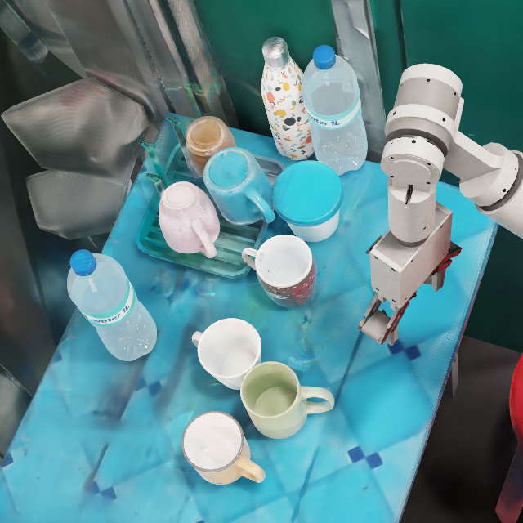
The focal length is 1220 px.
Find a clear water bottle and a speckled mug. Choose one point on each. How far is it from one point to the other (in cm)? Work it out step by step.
Clear water bottle: pixel (123, 333), depth ≈ 169.0 cm
Speckled mug: pixel (285, 274), depth ≈ 179.8 cm
Gap across the image ≈ 24.1 cm
Depth gap = 179.8 − 169.0 = 10.8 cm
Total distance = √(gap across the image² + depth gap²) = √(24.1² + 10.8²) = 26.4 cm
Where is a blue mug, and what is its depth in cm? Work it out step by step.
Pixel: (239, 194)
Edges: (219, 151), (258, 220)
Apparent size = √((258 − 219)² + (220 − 151)²) = 79 px
True size ≈ 11.6 cm
Distance = focal length × true size / apparent size = 1220 × 11.6 / 79 = 179.1 cm
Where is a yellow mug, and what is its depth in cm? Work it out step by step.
Pixel: (224, 445)
Edges: (199, 415), (233, 481)
Apparent size = √((233 − 199)² + (481 − 415)²) = 74 px
True size ≈ 10.6 cm
Distance = focal length × true size / apparent size = 1220 × 10.6 / 74 = 174.8 cm
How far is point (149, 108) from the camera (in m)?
2.351
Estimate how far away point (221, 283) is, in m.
1.816
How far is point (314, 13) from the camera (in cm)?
163.2
